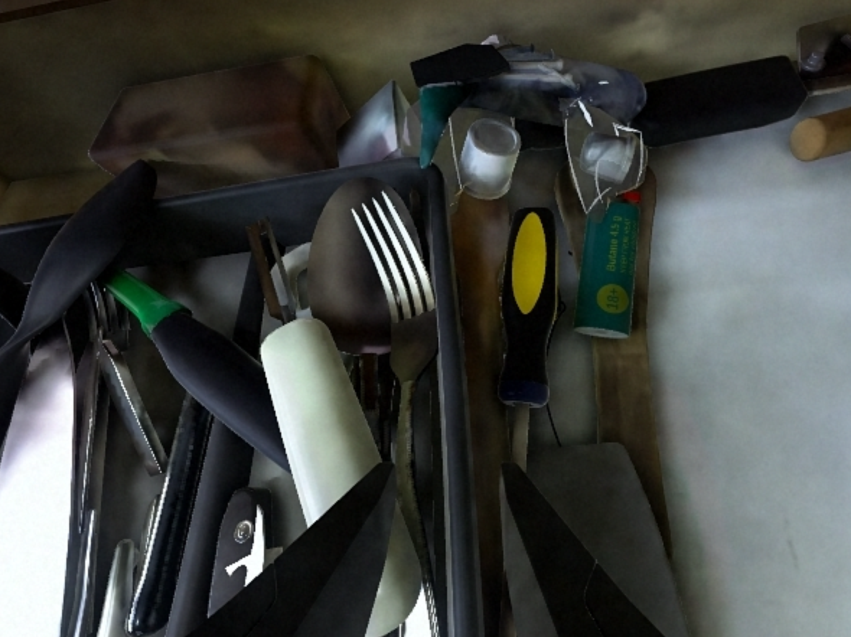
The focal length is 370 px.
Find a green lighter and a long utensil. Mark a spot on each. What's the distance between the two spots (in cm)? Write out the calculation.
Green lighter: at (613, 251), depth ≈ 17.3 cm
Long utensil: at (3, 375), depth ≈ 16.4 cm
Offset across the image ≈ 28.3 cm
Depth offset = 17.3 - 16.4 = 0.9 cm
Distance = sqrt(offset across the image^2 + depth offset^2) = sqrt(28.3^2 + 0.9^2) = 28.3 cm
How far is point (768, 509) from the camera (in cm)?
14.3
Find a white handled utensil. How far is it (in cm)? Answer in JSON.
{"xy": [323, 398], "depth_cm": 13.2}
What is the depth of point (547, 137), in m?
0.21
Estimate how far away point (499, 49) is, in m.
0.19
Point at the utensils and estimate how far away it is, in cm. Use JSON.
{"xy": [26, 575], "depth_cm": 14.3}
